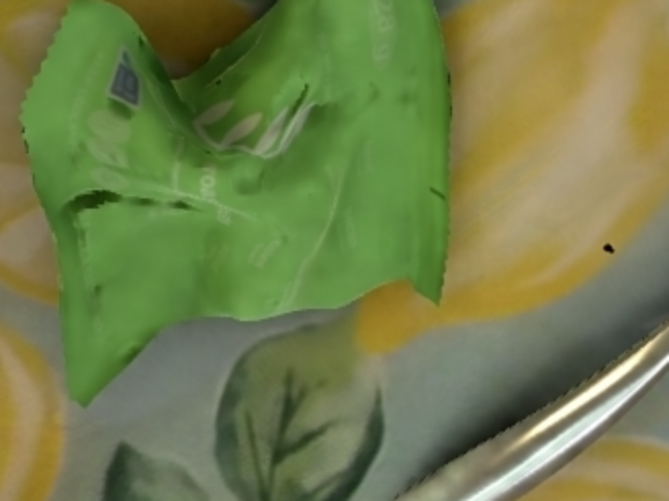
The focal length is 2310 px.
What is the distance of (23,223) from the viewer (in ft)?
1.455

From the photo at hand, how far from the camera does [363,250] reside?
444 mm

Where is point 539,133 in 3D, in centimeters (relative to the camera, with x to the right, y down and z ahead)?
(3.9, -2.2, 44.5)

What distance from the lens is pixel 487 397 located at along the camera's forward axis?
0.481 meters

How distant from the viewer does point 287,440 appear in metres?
0.479

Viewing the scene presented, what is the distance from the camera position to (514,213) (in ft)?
1.496

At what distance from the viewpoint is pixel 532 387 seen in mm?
482

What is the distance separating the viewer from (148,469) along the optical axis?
18.99 inches

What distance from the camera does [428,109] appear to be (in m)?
0.431

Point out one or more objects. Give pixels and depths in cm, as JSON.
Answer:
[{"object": "green packet", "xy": [134, 160], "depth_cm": 39.0}]
